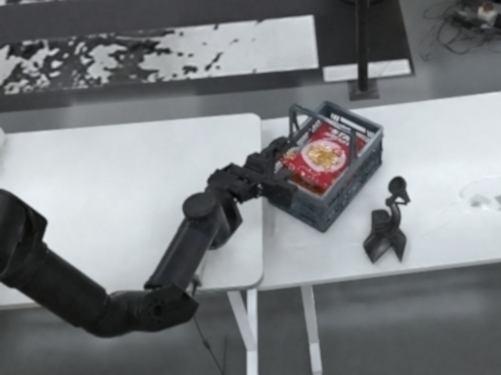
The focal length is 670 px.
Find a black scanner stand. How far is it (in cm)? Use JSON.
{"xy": [381, 219], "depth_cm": 179.7}
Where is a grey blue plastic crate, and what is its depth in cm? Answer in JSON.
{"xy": [306, 212], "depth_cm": 178.6}
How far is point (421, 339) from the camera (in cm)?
237.1
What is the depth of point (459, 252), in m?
1.747
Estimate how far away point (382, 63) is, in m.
3.234
